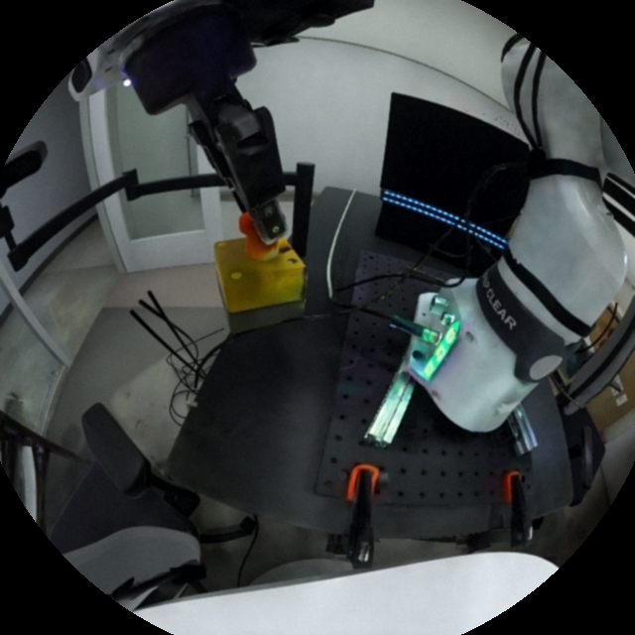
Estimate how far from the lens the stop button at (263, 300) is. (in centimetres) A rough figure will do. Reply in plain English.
Around 19 cm.
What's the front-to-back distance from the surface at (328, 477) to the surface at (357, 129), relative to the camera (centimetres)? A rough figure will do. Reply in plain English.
by 115 cm
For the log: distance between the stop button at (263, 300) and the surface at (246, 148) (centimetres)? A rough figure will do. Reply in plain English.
I get 12 cm.
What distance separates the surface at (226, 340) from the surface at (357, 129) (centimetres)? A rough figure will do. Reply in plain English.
Straight line: 183 cm.
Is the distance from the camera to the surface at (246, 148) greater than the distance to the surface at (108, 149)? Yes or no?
No
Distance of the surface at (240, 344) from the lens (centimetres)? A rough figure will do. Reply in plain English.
Depth: 31 cm.
